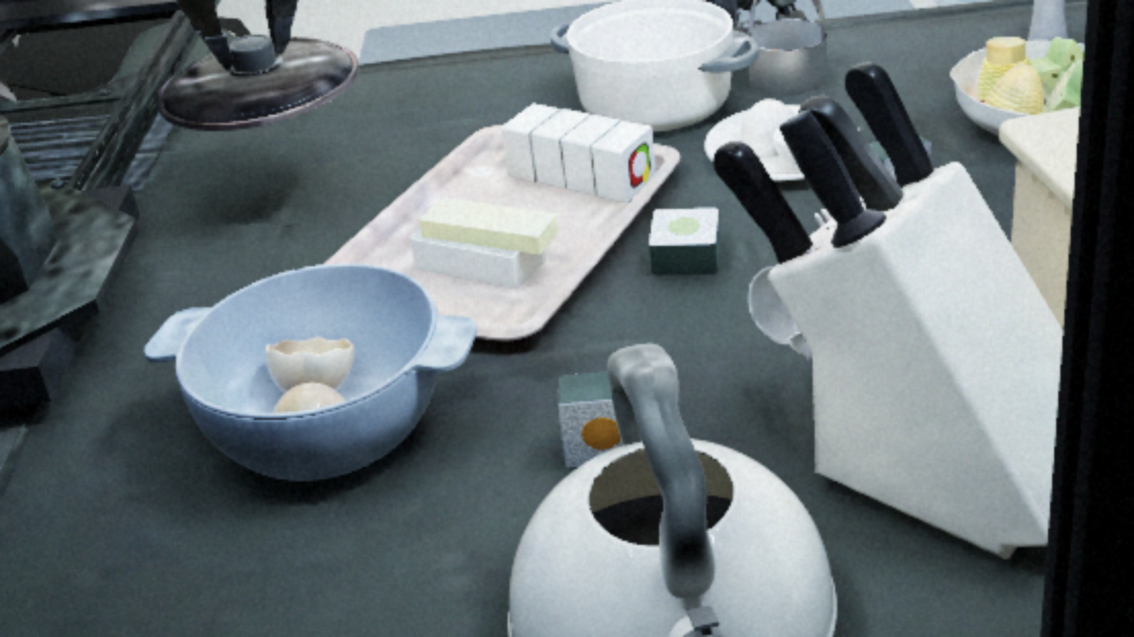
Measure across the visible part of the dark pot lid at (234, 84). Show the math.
Physical size ≈ 12.1 cm
Opposite edges: (157, 104), (356, 55)
Apparent size = √((356 - 157)² + (104 - 55)²) = 205 px
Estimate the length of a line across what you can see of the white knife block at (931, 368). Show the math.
Physical size ≈ 14.2 cm
Opposite edges: (891, 209), (976, 546)
Apparent size = √((976 - 891)² + (546 - 209)²) = 348 px
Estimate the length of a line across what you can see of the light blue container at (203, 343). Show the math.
Physical size ≈ 12.2 cm
Opposite edges: (217, 448), (394, 270)
Apparent size = √((394 - 217)² + (448 - 270)²) = 251 px
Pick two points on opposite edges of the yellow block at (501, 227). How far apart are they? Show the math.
Physical size ≈ 7.8 cm
Opposite edges: (421, 216), (556, 235)
Apparent size = √((556 - 421)² + (235 - 216)²) = 136 px
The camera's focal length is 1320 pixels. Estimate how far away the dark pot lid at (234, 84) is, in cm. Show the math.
Depth = focal length · physical size / apparent size = 1320 · 12.1 / 205 = 77.9 cm
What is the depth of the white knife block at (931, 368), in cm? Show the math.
Depth = focal length · physical size / apparent size = 1320 · 14.2 / 348 = 53.9 cm
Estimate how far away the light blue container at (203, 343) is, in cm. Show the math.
Depth = focal length · physical size / apparent size = 1320 · 12.2 / 251 = 64.2 cm
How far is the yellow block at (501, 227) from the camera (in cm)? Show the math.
Depth = focal length · physical size / apparent size = 1320 · 7.8 / 136 = 75.7 cm
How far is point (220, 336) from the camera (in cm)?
64.5
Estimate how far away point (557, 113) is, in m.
0.839
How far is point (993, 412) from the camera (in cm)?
50.7
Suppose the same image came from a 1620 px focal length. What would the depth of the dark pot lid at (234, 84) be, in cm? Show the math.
Depth = focal length · physical size / apparent size = 1620 · 12.1 / 205 = 95.6 cm
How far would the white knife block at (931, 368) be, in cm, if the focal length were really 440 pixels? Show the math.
Depth = focal length · physical size / apparent size = 440 · 14.2 / 348 = 18.0 cm
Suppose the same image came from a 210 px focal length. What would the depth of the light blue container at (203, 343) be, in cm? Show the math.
Depth = focal length · physical size / apparent size = 210 · 12.2 / 251 = 10.2 cm
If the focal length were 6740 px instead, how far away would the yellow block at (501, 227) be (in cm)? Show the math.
Depth = focal length · physical size / apparent size = 6740 · 7.8 / 136 = 386.6 cm
